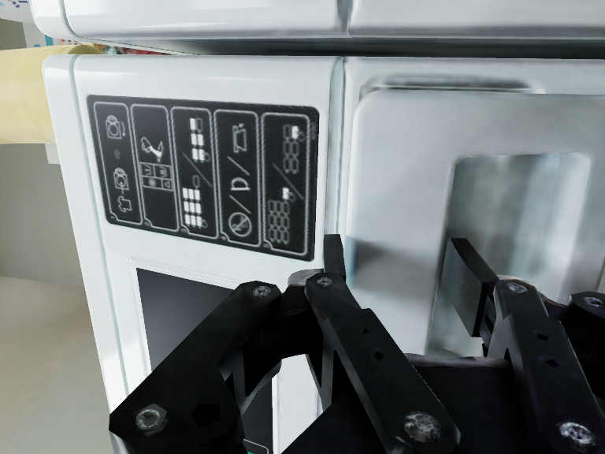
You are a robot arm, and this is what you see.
(1) Give the depth of the spot at pixel 539,176 relative to the camera. Give it in mm.
Solution: Roughly 154 mm.
(2) I want to know how far the spot at pixel 515,348 is from the camera. Give it in mm.
Solution: Roughly 90 mm.
(3) Out of the spot at pixel 450,41 and the spot at pixel 416,49, which one is the farther away?
Solution: The spot at pixel 416,49.
(4) Which has the lower depth value, the spot at pixel 443,184 or the spot at pixel 443,303?
Solution: The spot at pixel 443,184.
(5) Say the depth of the spot at pixel 350,260. Give it in mm.
Solution: Roughly 164 mm.
